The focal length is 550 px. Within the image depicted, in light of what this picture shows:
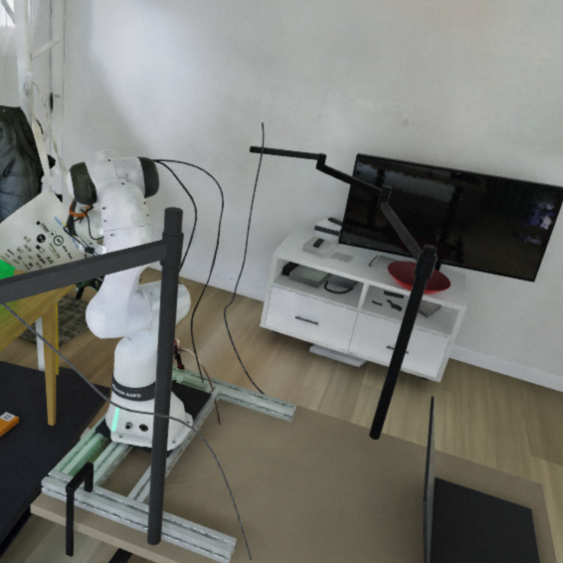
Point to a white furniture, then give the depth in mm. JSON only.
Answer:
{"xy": [296, 312], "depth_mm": 3179}

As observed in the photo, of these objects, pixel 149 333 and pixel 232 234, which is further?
pixel 232 234

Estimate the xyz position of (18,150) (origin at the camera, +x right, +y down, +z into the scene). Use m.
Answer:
(-0.839, -0.419, 1.769)

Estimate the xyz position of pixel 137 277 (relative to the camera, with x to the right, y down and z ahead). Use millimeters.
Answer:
(-330, -12, 1285)

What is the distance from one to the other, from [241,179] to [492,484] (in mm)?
2430

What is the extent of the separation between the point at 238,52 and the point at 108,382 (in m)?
1.96

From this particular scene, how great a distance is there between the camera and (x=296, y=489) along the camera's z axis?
1422mm

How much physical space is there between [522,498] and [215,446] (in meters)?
0.84

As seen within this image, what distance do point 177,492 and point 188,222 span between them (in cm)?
254.5

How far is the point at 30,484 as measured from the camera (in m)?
1.70

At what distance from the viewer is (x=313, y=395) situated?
297.5 centimetres

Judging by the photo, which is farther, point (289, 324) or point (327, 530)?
point (289, 324)

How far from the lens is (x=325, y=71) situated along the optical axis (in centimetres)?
307.4

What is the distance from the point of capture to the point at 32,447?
1.83 metres

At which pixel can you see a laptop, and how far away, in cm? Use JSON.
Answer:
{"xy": [473, 526], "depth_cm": 137.7}

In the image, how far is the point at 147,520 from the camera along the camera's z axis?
123.6cm

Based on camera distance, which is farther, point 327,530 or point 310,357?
point 310,357

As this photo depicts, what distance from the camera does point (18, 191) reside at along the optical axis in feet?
5.88

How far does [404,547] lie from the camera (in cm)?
131.9
